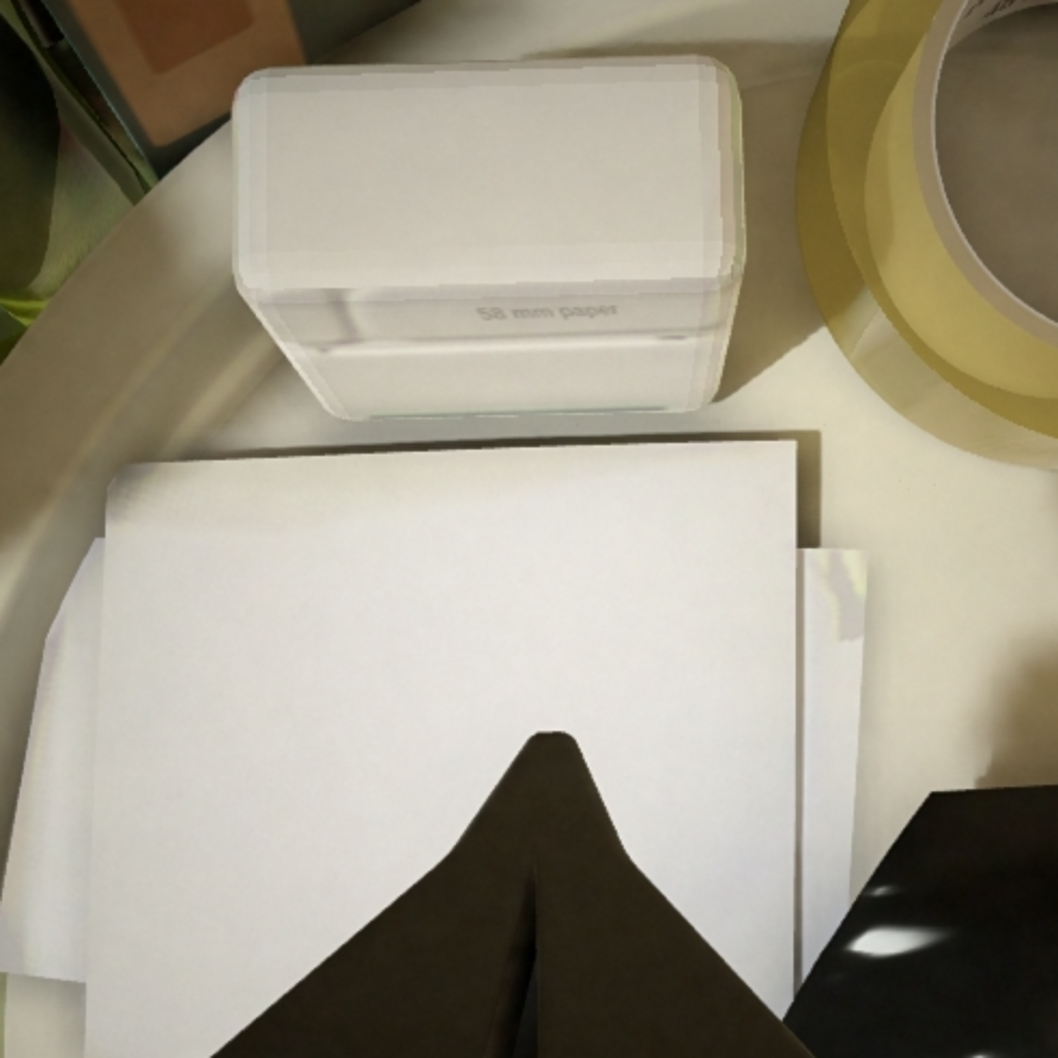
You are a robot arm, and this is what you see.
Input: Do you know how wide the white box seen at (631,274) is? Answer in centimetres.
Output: 7.8 centimetres
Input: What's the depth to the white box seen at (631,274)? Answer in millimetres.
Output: 219 millimetres
